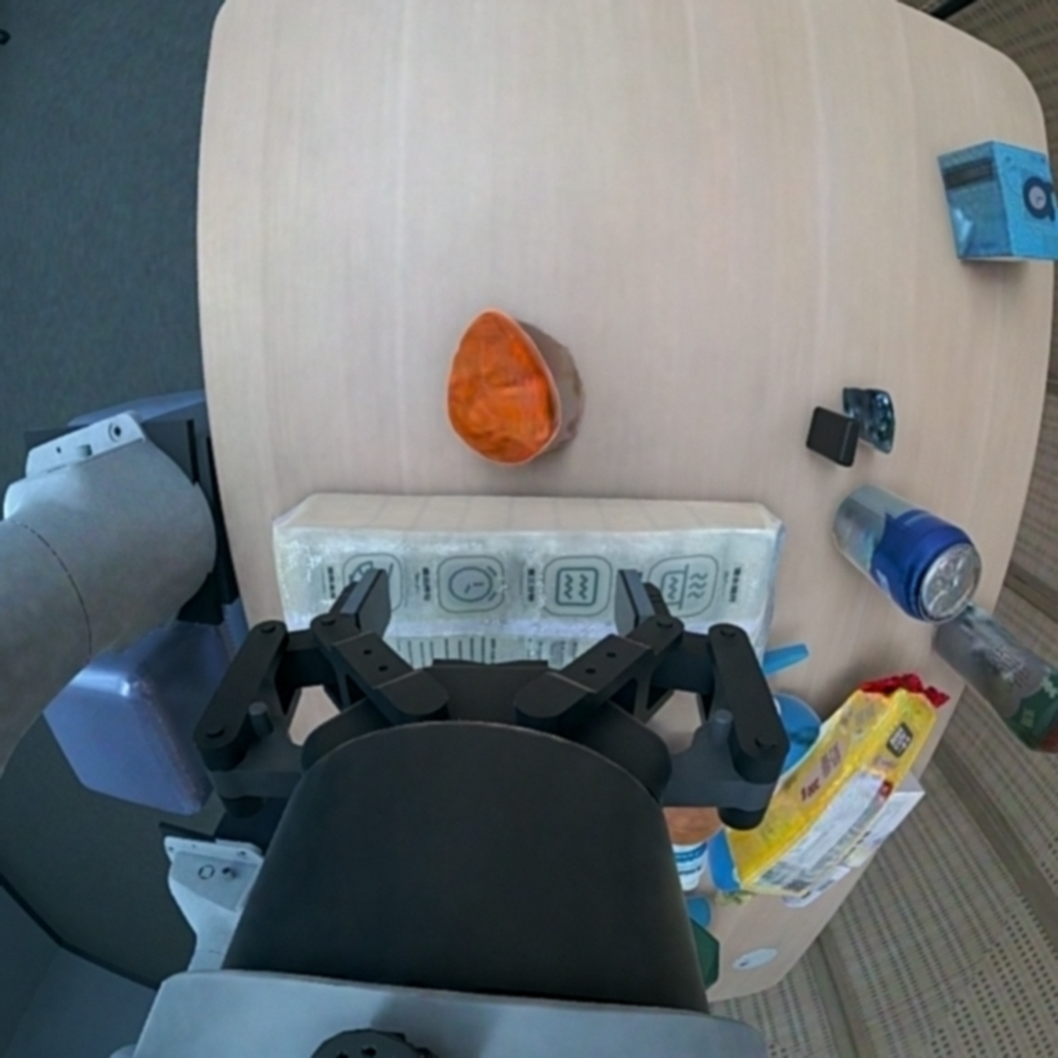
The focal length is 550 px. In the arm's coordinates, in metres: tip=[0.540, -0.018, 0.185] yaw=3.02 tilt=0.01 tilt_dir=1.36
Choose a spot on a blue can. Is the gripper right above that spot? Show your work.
Blue can: pixel (880, 520)
Going straight down, the gripper lands at: (513, 471)
Error right in the picture ≈ 0.245 m
Error up in the picture ≈ -0.010 m
Picture right, in the arm's axes = (cos(yaw), sin(yaw)) = (cos(3.02), sin(3.02)) = (-0.993, 0.121)
Picture up, in the arm's axes = (-sin(yaw), cos(yaw)) = (-0.121, -0.993)
Move = error right × picture right + error up × picture up = 0.245 × (-0.993, 0.121) + (-0.010) × (-0.121, -0.993) = (-0.242, 0.040) m
Target = tip + move = (0.540, -0.018) + (-0.242, 0.040) = (0.298, 0.022) m
Length of the move = √((-0.242)² + 0.040²) = 0.245 m
Lined up (within 0.02 m)? 0.245 ≥ 0.02, so no
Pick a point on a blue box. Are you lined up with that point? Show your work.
Blue box: pixel (998, 185)
Going straight down, the gripper lands at: (513, 471)
Error right in the picture ≈ 0.329 m
Error up in the picture ≈ 0.237 m
Picture right, in the arm's axes = (cos(yaw), sin(yaw)) = (cos(3.02), sin(3.02)) = (-0.993, 0.121)
Picture up, in the arm's axes = (-sin(yaw), cos(yaw)) = (-0.121, -0.993)
Move = error right × picture right + error up × picture up = 0.329 × (-0.993, 0.121) + 0.237 × (-0.121, -0.993) = (-0.355, -0.196) m
Target = tip + move = (0.540, -0.018) + (-0.355, -0.196) = (0.185, -0.214) m
Length of the move = √((-0.355)² + (-0.196)²) = 0.406 m
Lined up (within 0.02 m)? 0.406 ≥ 0.02, so no
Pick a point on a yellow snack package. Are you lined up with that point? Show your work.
Yellow snack package: pixel (807, 818)
Going straight down, the gripper lands at: (513, 471)
Error right in the picture ≈ 0.220 m
Error up in the picture ≈ -0.227 m
Picture right, in the arm's axes = (cos(yaw), sin(yaw)) = (cos(3.02), sin(3.02)) = (-0.993, 0.121)
Picture up, in the arm's axes = (-sin(yaw), cos(yaw)) = (-0.121, -0.993)
Move = error right × picture right + error up × picture up = 0.220 × (-0.993, 0.121) + (-0.227) × (-0.121, -0.993) = (-0.191, 0.252) m
Target = tip + move = (0.540, -0.018) + (-0.191, 0.252) = (0.349, 0.234) m
Length of the move = √((-0.191)² + 0.252²) = 0.316 m
Lined up (within 0.02 m)? 0.316 ≥ 0.02, so no
